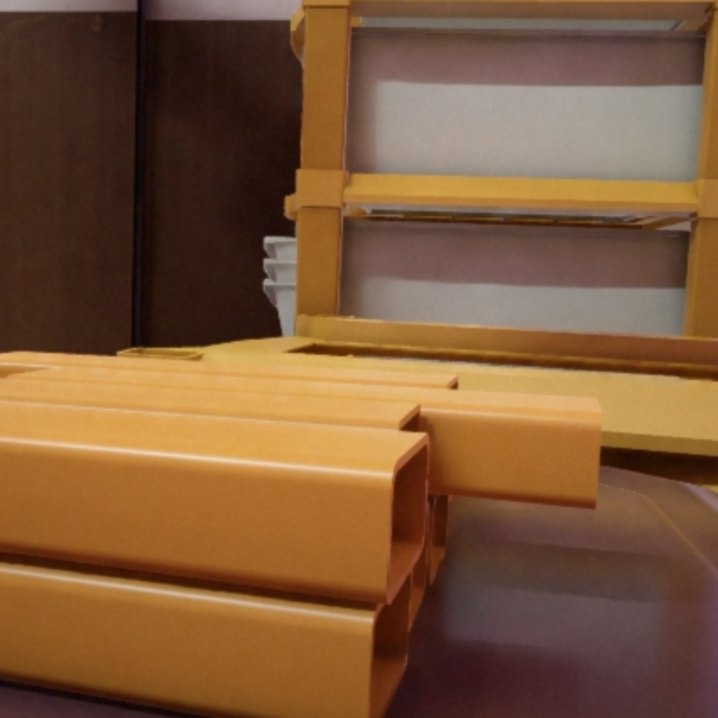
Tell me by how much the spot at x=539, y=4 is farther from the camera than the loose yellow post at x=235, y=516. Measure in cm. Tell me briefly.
55.8 cm more distance.
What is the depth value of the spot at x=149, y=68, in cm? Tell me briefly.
Looks like 151.9 cm.
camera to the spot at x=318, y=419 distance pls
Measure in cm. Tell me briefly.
Looks like 16.9 cm.
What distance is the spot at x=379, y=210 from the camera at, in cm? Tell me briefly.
It's roughly 91.7 cm from the lens.
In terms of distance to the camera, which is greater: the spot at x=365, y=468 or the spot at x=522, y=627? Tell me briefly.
The spot at x=522, y=627 is deeper.
